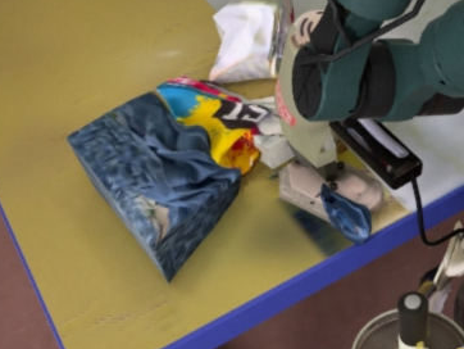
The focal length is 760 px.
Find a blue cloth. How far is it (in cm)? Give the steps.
Position in the image: (344, 217)
Endpoints: (323, 204), (371, 230)
Apparent size = √((371 - 323)² + (230 - 204)²) = 55 px
Actual size ≈ 5.9 cm
Depth = focal length · actual size / apparent size = 760 · 5.9 / 55 = 81.5 cm
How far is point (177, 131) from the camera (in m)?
0.912
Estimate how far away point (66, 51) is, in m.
1.154
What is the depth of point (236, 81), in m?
1.046
